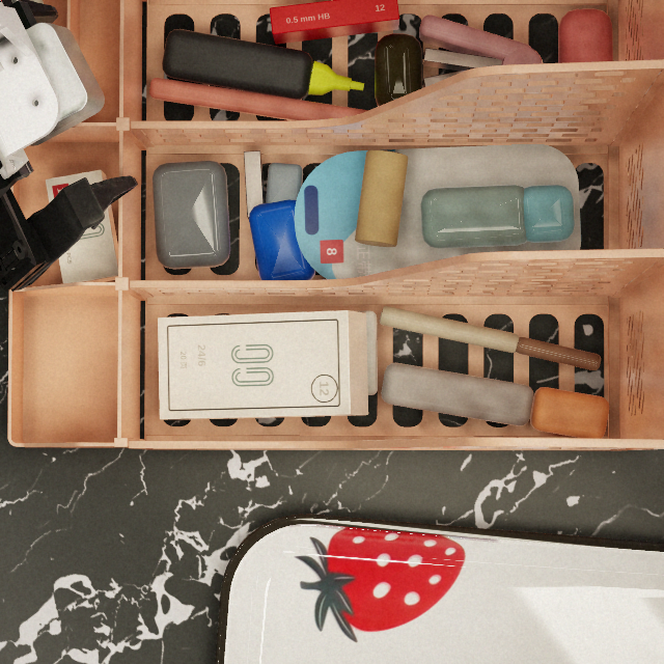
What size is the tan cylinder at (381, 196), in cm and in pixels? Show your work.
Physical size ~ 4.9 cm
Edges: (375, 245), (387, 151)
Size in the image = sqrt((387 - 375)**2 + (245 - 151)**2) = 95 px
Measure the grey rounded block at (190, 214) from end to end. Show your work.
Physical size ~ 5.6 cm
Edges: (188, 160), (193, 267)
Size in the image = sqrt((193 - 188)**2 + (267 - 160)**2) = 107 px
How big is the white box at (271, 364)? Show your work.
Physical size ~ 10.9 cm
Edges: (158, 367), (367, 362)
Size in the image = sqrt((367 - 158)**2 + (367 - 362)**2) = 209 px
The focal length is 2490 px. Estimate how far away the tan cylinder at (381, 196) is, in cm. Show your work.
Distance from the camera = focal length * physical size / size in the image = 2490 * 4.9 / 95 = 128.4 cm
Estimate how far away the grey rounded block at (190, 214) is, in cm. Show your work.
Distance from the camera = focal length * physical size / size in the image = 2490 * 5.6 / 107 = 130.3 cm
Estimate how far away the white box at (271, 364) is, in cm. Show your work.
Distance from the camera = focal length * physical size / size in the image = 2490 * 10.9 / 209 = 129.9 cm
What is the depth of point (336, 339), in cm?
126.0
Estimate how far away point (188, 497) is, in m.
1.32
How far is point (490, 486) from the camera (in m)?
1.32
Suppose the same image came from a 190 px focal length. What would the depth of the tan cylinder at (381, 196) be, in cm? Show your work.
Distance from the camera = focal length * physical size / size in the image = 190 * 4.9 / 95 = 9.8 cm
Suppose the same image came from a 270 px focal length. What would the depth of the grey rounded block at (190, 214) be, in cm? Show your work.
Distance from the camera = focal length * physical size / size in the image = 270 * 5.6 / 107 = 14.1 cm
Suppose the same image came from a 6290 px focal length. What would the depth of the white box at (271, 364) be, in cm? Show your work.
Distance from the camera = focal length * physical size / size in the image = 6290 * 10.9 / 209 = 328.0 cm
